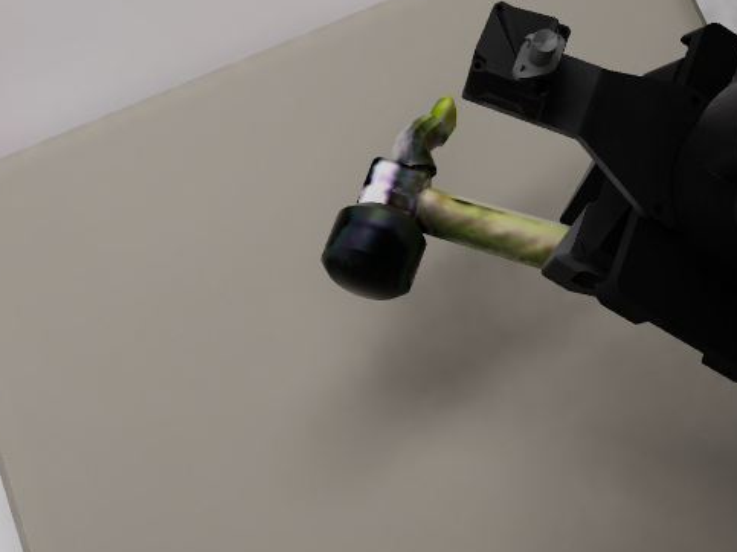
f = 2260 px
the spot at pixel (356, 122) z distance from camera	35.9 in
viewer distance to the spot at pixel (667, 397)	33.7 in
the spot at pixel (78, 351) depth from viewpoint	34.7 in
